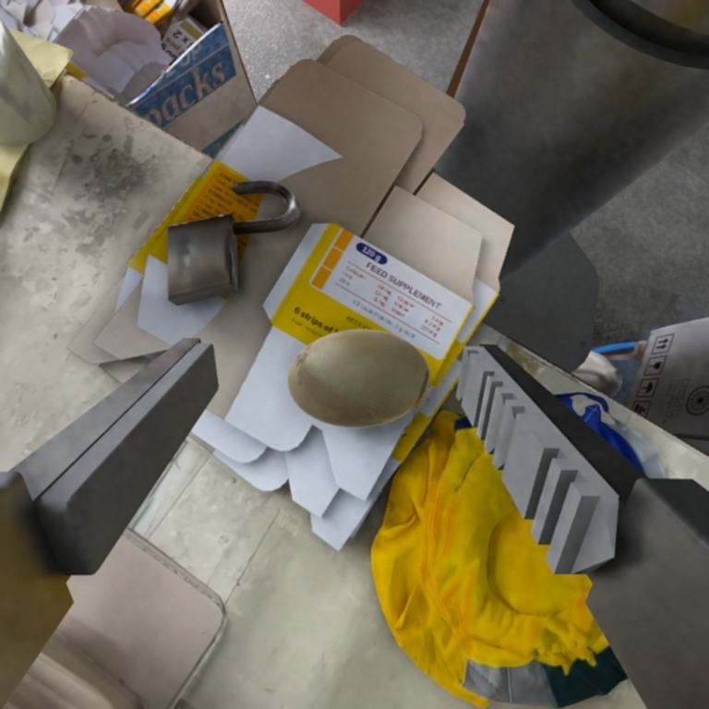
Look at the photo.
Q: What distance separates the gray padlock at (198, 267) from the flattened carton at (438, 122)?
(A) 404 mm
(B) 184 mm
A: B
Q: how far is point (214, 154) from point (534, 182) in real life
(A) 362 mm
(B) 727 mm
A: B
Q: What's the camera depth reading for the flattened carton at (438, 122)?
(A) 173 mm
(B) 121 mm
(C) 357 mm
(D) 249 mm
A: D
